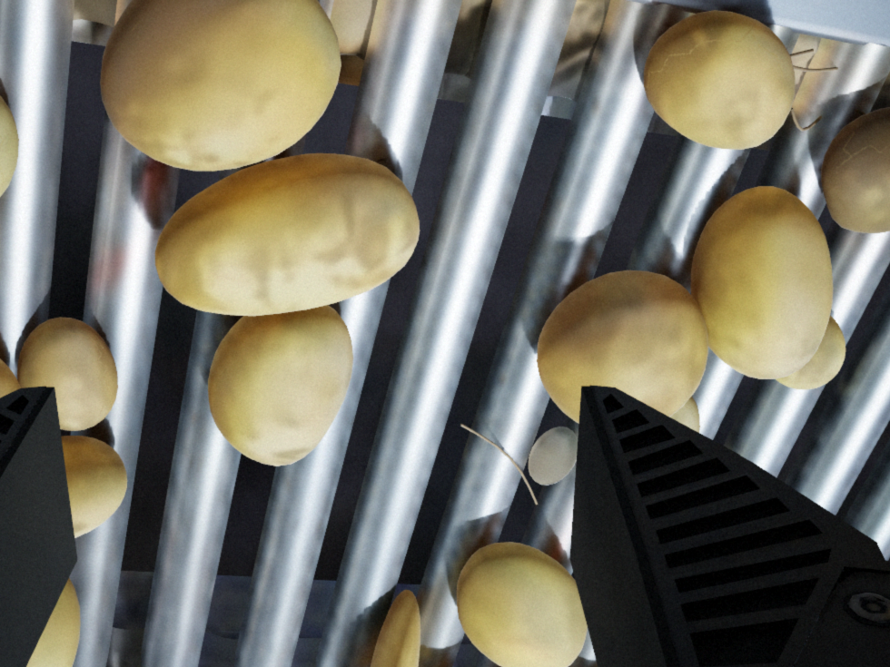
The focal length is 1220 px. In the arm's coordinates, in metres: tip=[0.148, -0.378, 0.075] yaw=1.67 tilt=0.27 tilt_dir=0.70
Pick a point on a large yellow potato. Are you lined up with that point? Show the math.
Large yellow potato: pixel (749, 322)
Going straight down, the gripper lands at: (263, 71)
Gap right in the image ≈ 0.129 m
Gap up in the image ≈ -0.081 m
Image right, in the arm's axes = (cos(yaw), sin(yaw)) = (cos(1.67), sin(1.67)) = (-0.099, 0.995)
Image up, in the arm's axes = (-sin(yaw), cos(yaw)) = (-0.995, -0.099)
Move = gap right × image right + gap up × image up = 0.129 × (-0.099, 0.995) + (-0.081) × (-0.995, -0.099) = (0.068, 0.136) m
Target = tip + move = (0.148, -0.378) + (0.068, 0.136) = (0.216, -0.242) m
Distance to move = √(0.068² + 0.136²) = 0.152 m
Lined up (within 0.02 m)? 0.152 ≥ 0.02, so no
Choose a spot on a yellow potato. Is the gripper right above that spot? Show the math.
Yellow potato: pixel (333, 218)
Going straight down, the gripper lands at: (263, 71)
Gap right in the image ≈ 0.015 m
Gap up in the image ≈ -0.041 m
Image right, in the arm's axes = (cos(yaw), sin(yaw)) = (cos(1.67), sin(1.67)) = (-0.099, 0.995)
Image up, in the arm's axes = (-sin(yaw), cos(yaw)) = (-0.995, -0.099)
Move = gap right × image right + gap up × image up = 0.015 × (-0.099, 0.995) + (-0.041) × (-0.995, -0.099) = (0.039, 0.019) m
Target = tip + move = (0.148, -0.378) + (0.039, 0.019) = (0.187, -0.359) m
Distance to move = √(0.039² + 0.019²) = 0.043 m
Lined up (within 0.02 m)? 0.043 ≥ 0.02, so no
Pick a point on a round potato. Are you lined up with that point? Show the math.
Round potato: pixel (729, 88)
Going straight down, the gripper lands at: (263, 71)
Gap right in the image ≈ 0.116 m
Gap up in the image ≈ -0.017 m
Image right, in the arm's axes = (cos(yaw), sin(yaw)) = (cos(1.67), sin(1.67)) = (-0.099, 0.995)
Image up, in the arm's axes = (-sin(yaw), cos(yaw)) = (-0.995, -0.099)
Move = gap right × image right + gap up × image up = 0.116 × (-0.099, 0.995) + (-0.017) × (-0.995, -0.099) = (0.005, 0.117) m
Target = tip + move = (0.148, -0.378) + (0.005, 0.117) = (0.153, -0.261) m
Distance to move = √(0.005² + 0.117²) = 0.117 m
Lined up (within 0.02 m)? 0.117 ≥ 0.02, so no
